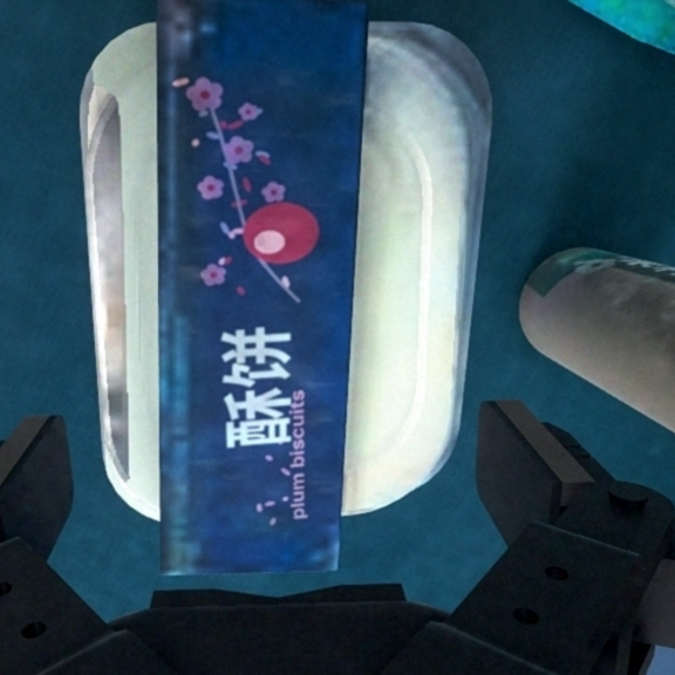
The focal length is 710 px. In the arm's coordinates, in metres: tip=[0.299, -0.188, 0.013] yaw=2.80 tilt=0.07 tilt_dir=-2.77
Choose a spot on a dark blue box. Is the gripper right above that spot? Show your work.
Dark blue box: at (278, 462)
Where the gripper would land: (257, 356)
Offset right in the image ~ 0.005 m
Offset up in the image ~ -0.035 m
Image right, in the arm's axes = (cos(yaw), sin(yaw)) = (cos(2.80), sin(2.80)) = (-0.942, 0.335)
Image up, in the arm's axes = (-sin(yaw), cos(yaw)) = (-0.335, -0.942)
Move = offset right * image right + offset up * image up = 0.005 * (-0.942, 0.335) + (-0.035) * (-0.335, -0.942) = (0.007, 0.035) m
Goal = tip + move = (0.299, -0.188) + (0.007, 0.035) = (0.306, -0.153) m
Length of the move = sqrt(0.007**2 + 0.035**2) = 0.036 m
Lined up (within 0.02 m)? 0.036 >= 0.02, so no
